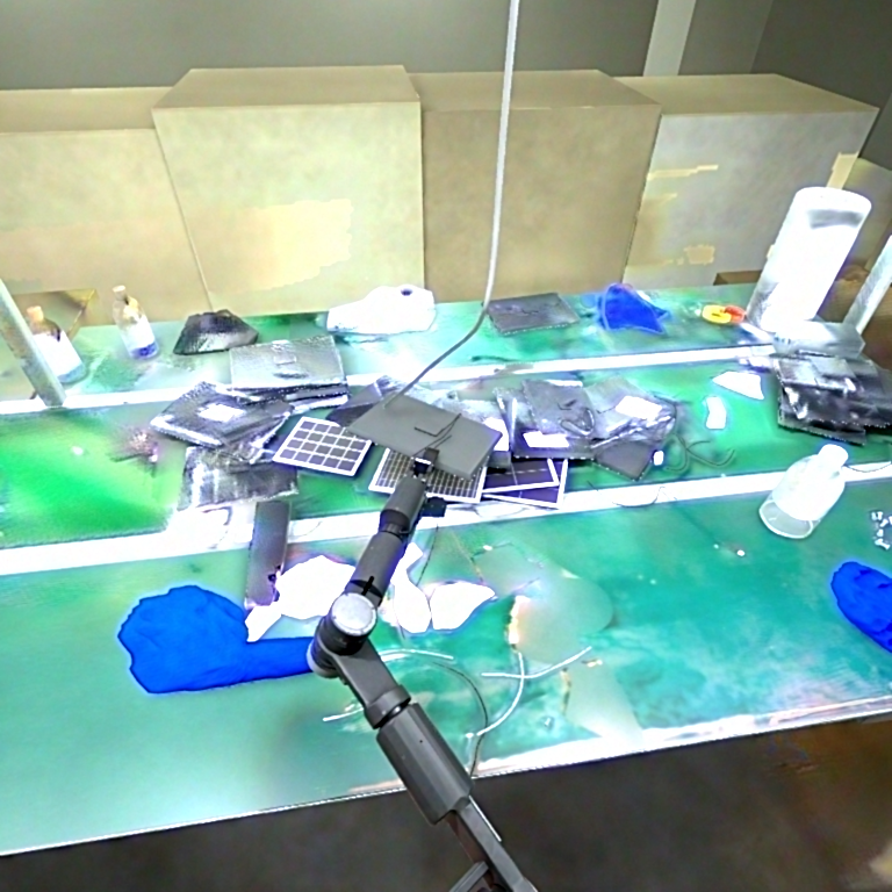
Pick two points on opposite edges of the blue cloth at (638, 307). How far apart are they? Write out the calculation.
Real size ≈ 16.6 cm
Opposite edges: (605, 305), (662, 309)
Size in pixels = √((662 - 605)² + (309 - 305)²) = 57 px
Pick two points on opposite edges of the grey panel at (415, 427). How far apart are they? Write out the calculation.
Real size ≈ 23.1 cm
Opposite edges: (370, 409), (488, 457)
Size in pixels = √((488 - 370)² + (457 - 409)²) = 127 px
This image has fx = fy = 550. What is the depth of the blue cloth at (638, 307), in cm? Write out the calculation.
Distance = focal length × real size / size in pixels = 550 × 16.6 / 57 = 160.2 cm
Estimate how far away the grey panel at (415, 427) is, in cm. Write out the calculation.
Distance = focal length × real size / size in pixels = 550 × 23.1 / 127 = 100.0 cm
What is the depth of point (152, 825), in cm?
66.3
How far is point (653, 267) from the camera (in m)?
2.430
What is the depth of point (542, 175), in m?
2.108
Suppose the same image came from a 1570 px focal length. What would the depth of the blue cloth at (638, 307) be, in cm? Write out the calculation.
Distance = focal length × real size / size in pixels = 1570 × 16.6 / 57 = 457.2 cm
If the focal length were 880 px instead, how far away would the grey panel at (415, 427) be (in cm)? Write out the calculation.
Distance = focal length × real size / size in pixels = 880 × 23.1 / 127 = 160.1 cm
